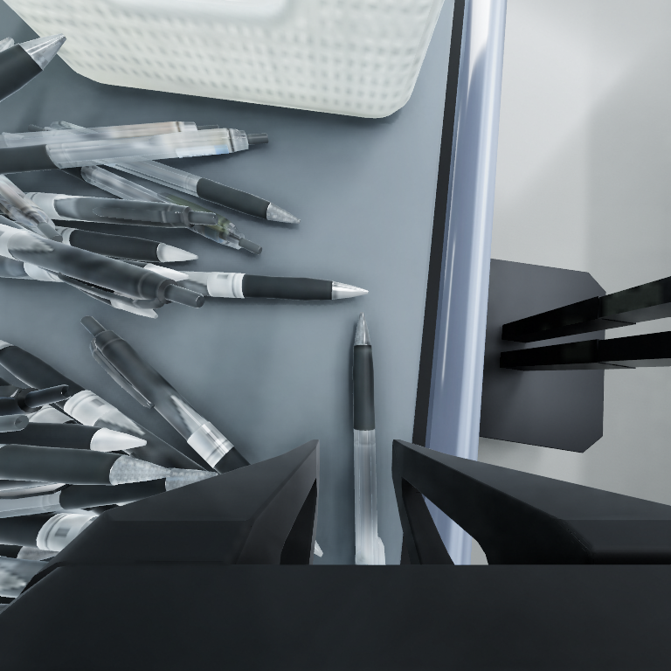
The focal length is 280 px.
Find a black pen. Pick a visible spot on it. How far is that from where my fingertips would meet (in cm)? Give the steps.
Where the fingertips would meet: at (356, 458), depth ≈ 10.3 cm
Black pen: at (189, 217), depth ≈ 11.9 cm
Forward = object depth − fingertip depth = 11.9 − 10.3 = 1.6 cm
Right of the fingertips ≈ -7.0 cm
Down from the fingertips ≈ -9.5 cm
Distance = √(forward² + right² + down²) = √(1.6² + (-7.0)² + (-9.5)²) = 11.9 cm
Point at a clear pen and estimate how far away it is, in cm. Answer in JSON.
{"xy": [364, 551], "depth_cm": 10.8}
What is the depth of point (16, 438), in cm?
9.6
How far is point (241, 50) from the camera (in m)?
0.12
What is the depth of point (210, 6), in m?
0.10
